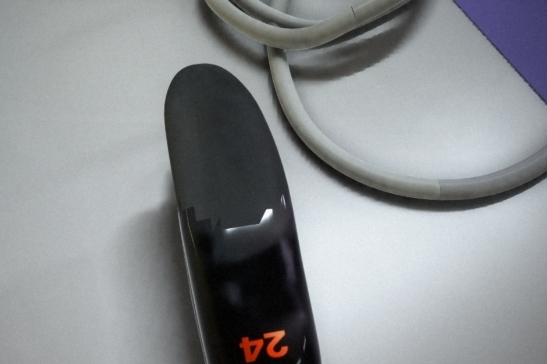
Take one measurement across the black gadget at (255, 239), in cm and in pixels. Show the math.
Actual size ≈ 3.7 cm
Opposite edges: (184, 254), (297, 232)
Size in the image = √((297 - 184)² + (254 - 232)²) = 115 px
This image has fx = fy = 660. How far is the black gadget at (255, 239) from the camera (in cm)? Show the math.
Depth = focal length · actual size / size in the image = 660 · 3.7 / 115 = 21.2 cm
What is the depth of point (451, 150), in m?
0.289
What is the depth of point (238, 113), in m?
0.230
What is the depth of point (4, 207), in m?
0.282
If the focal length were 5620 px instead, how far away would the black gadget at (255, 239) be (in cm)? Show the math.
Depth = focal length · actual size / size in the image = 5620 · 3.7 / 115 = 180.8 cm
